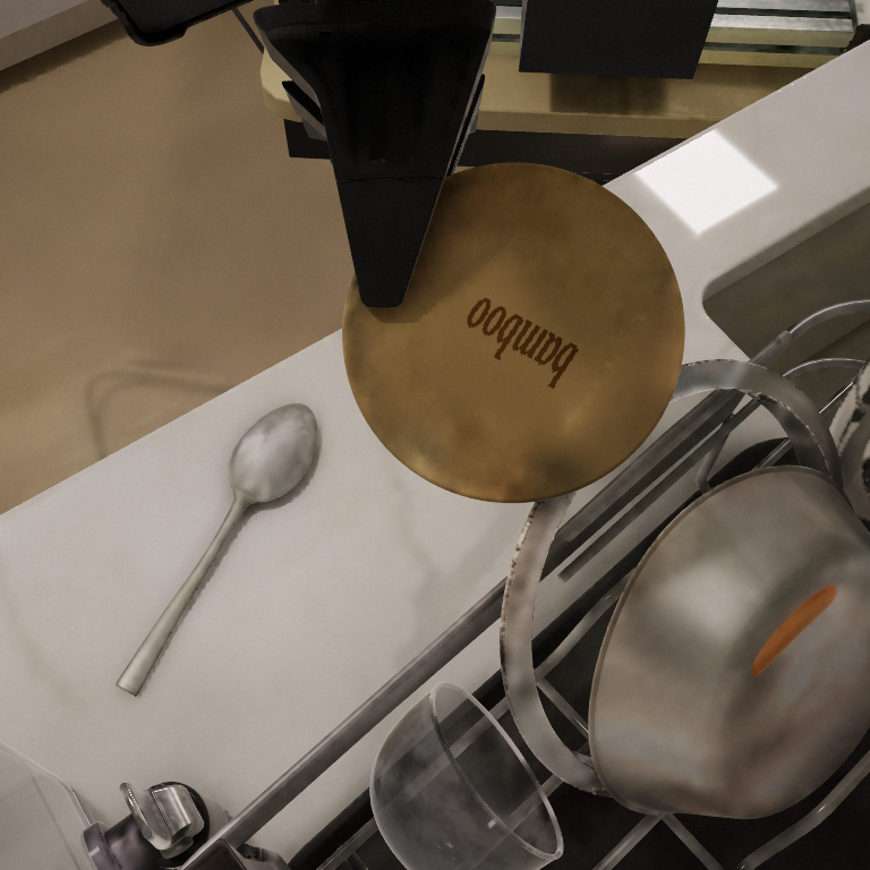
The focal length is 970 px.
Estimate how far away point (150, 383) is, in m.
1.598
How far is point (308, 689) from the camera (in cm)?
42.1
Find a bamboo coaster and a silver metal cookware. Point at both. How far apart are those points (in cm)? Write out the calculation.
Bamboo coaster: pixel (564, 309), depth ≈ 26.6 cm
Silver metal cookware: pixel (653, 723), depth ≈ 28.7 cm
Offset across the image ≈ 12.4 cm
Depth offset = 28.7 − 26.6 = 2.1 cm
Straight-line distance = √(offset across the image² + depth offset²) = √(12.4² + 2.1²) = 12.6 cm
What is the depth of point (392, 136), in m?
0.254
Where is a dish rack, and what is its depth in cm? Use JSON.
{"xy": [213, 854], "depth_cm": 23.9}
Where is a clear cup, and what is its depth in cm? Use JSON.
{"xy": [423, 774], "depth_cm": 29.3}
